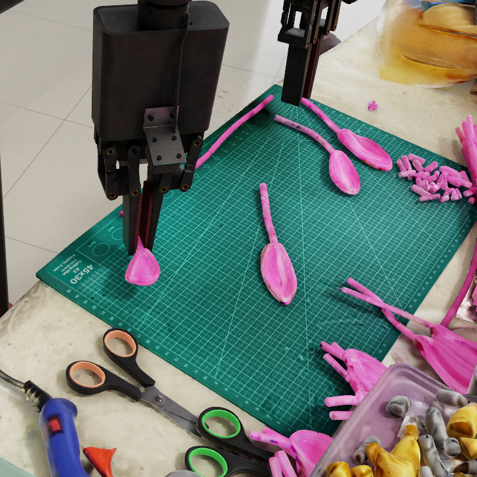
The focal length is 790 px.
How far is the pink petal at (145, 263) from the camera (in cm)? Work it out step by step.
Physical size: about 2.7 cm
Edges: (131, 258), (159, 268)
Apparent size = sqrt((159 - 131)^2 + (268 - 258)^2) = 30 px
Depth = focal length * physical size / apparent size = 790 * 2.7 / 30 = 71.1 cm
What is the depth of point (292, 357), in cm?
68.7
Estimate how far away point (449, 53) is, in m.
1.01
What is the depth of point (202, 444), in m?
0.62
